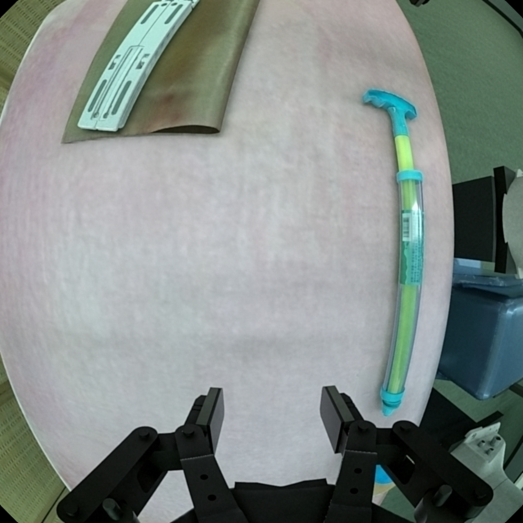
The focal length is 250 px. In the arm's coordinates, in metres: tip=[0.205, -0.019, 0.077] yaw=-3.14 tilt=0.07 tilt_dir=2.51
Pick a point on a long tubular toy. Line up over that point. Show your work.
Long tubular toy: pixel (405, 312)
Where the gripper would land: (260, 329)
Offset right in the picture ≈ 0.154 m
Offset up in the picture ≈ 0.018 m
Picture right, in the arm's axes = (cos(yaw), sin(yaw)) = (cos(-3.14), sin(-3.14)) = (-1.000, -0.002)
Picture up, in the arm's axes = (-sin(yaw), cos(yaw)) = (0.002, -1.000)
Move = offset right × picture right + offset up × picture up = 0.154 × (-1.000, -0.002) + 0.018 × (0.002, -1.000) = (-0.154, -0.018) m
New position = tip + move = (0.205, -0.019) + (-0.154, -0.018) = (0.051, -0.037) m
Length of the move = √((-0.154)² + (-0.018)²) = 0.155 m
Lined up before the move (within 0.02 m)? 0.155 ≥ 0.02, so no
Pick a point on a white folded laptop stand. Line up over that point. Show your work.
White folded laptop stand: pixel (130, 67)
Where the gripper would land: (260, 329)
Offset right in the picture ≈ -0.154 m
Offset up in the picture ≈ 0.299 m
Picture right, in the arm's axes = (cos(yaw), sin(yaw)) = (cos(-3.14), sin(-3.14)) = (-1.000, -0.002)
Picture up, in the arm's axes = (-sin(yaw), cos(yaw)) = (0.002, -1.000)
Move = offset right × picture right + offset up × picture up = -0.154 × (-1.000, -0.002) + 0.299 × (0.002, -1.000) = (0.155, -0.299) m
New position = tip + move = (0.205, -0.019) + (0.155, -0.299) = (0.360, -0.318) m
Length of the move = √(0.155² + (-0.299)²) = 0.337 m
Lined up before the move (within 0.02 m)? 0.337 ≥ 0.02, so no
